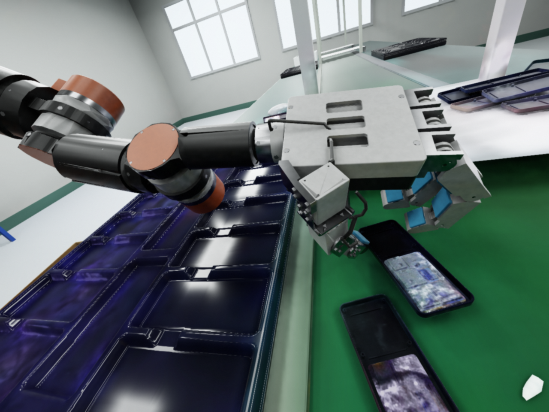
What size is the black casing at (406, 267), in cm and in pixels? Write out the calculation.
True span ~ 13.0 cm
Edge pixels: (364, 227), (451, 311)
Span in the image = sqrt((451 - 364)**2 + (311 - 227)**2) = 121 px
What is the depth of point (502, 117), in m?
0.390
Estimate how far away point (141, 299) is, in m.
0.267
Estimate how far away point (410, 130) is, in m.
0.187
